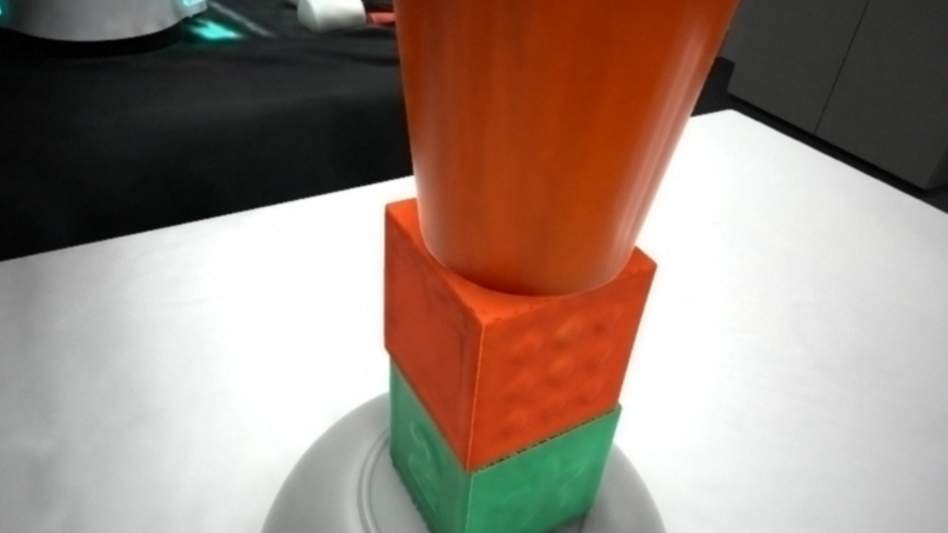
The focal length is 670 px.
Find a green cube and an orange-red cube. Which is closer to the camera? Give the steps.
Green cube: at (535, 480), depth ≈ 20.0 cm
Orange-red cube: at (455, 326), depth ≈ 16.2 cm
Comparison: 16.2 < 20.0
Answer: orange-red cube
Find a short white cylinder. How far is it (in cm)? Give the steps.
Pixel: (347, 8)
Edge pixels: (297, 15), (364, 9)
Size in pixels = sqrt((364 - 297)^2 + (15 - 9)^2) = 67 px
Physical size ≈ 6.6 cm
Distance from the camera = focal length * physical size / size in pixels = 670 * 6.6 / 67 = 66.0 cm
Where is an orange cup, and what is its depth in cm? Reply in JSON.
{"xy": [548, 77], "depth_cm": 11.9}
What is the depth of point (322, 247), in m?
0.47
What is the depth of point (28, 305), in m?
0.39
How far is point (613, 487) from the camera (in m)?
0.25
